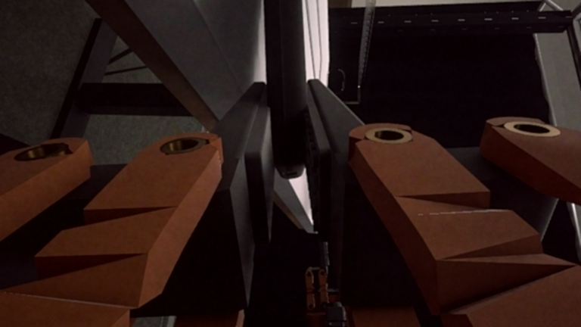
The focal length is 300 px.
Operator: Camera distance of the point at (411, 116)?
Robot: roughly 1.77 meters
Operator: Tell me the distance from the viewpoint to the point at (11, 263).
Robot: roughly 0.30 meters
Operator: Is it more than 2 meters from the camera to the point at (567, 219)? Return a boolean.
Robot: false
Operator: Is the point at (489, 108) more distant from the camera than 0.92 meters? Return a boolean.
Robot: true
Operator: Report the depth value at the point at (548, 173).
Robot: roughly 0.03 meters
